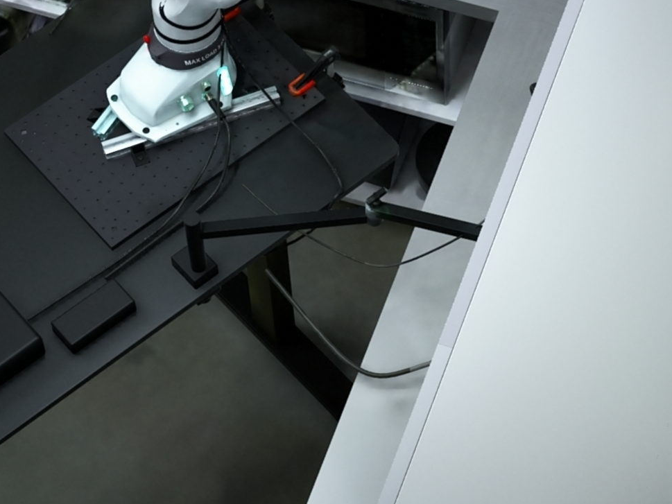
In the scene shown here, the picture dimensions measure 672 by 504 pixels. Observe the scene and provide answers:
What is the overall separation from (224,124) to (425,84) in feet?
2.096

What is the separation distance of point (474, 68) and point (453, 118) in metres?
0.121

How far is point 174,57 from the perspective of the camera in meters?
4.606

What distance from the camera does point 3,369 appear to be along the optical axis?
175.62 inches

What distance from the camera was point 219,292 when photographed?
18.383 feet

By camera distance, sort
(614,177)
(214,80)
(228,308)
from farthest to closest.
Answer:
(228,308), (214,80), (614,177)

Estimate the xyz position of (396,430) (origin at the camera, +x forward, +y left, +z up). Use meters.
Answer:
(4.469, -0.096, -0.284)

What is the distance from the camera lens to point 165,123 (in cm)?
468.4

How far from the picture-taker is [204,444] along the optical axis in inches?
216.94

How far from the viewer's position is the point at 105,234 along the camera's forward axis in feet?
15.169

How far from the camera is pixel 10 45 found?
5.727 m

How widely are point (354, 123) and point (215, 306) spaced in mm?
1030

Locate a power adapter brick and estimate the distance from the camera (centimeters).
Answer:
(95, 309), 452.7 centimeters

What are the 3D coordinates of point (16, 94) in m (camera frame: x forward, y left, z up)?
(4.790, 0.546, 0.269)

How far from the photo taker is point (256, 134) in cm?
471.7

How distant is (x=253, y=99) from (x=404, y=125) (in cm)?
89.6

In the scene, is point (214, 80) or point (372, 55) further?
point (372, 55)

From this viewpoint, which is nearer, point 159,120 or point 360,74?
point 159,120
